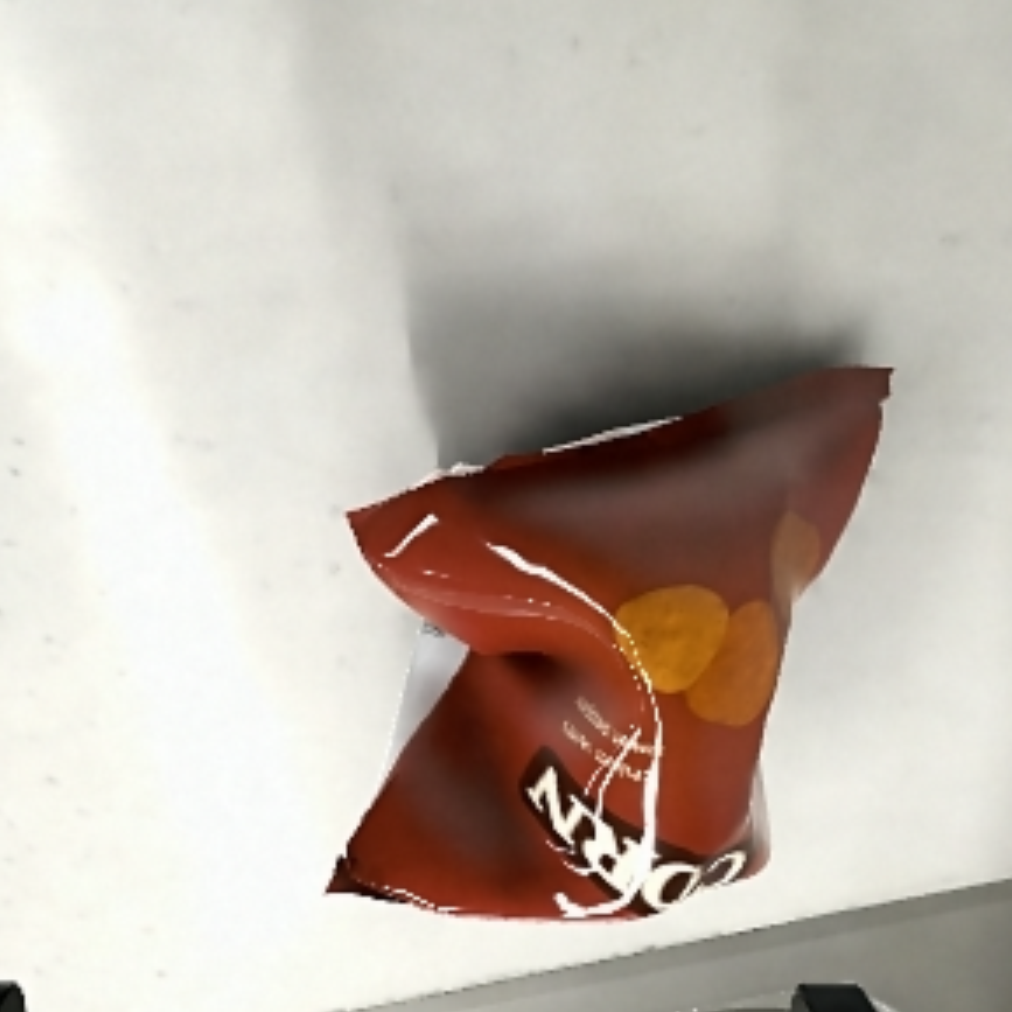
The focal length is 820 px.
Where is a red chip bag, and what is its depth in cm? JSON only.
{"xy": [632, 663], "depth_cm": 16.3}
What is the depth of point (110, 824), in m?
0.249
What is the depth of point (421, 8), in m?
0.170
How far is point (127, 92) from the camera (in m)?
0.172
